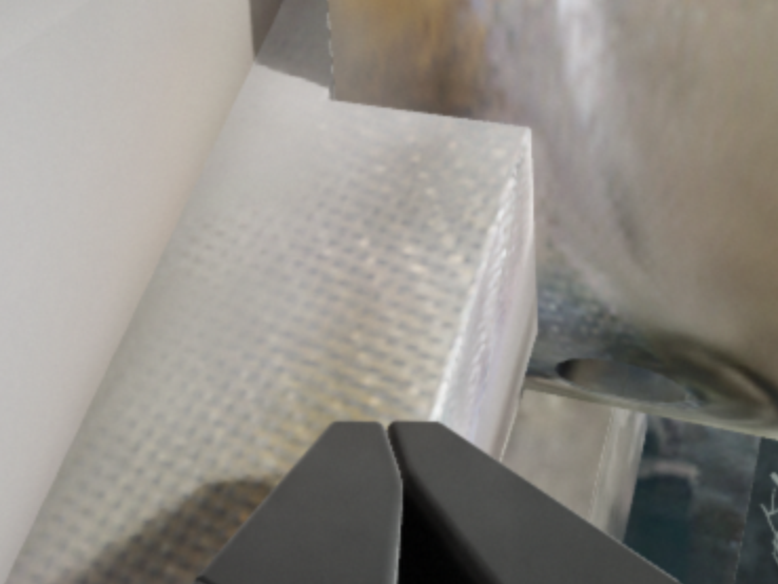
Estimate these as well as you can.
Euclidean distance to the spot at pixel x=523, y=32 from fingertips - 49 millimeters
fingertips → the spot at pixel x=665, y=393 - 86 millimeters
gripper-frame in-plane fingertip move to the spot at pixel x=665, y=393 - right by 44 millimeters, down by 25 millimeters
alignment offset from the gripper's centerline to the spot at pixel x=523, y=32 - right by 16 millimeters, up by 29 millimeters
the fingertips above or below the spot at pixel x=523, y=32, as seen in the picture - below
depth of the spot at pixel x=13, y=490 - 120 millimeters
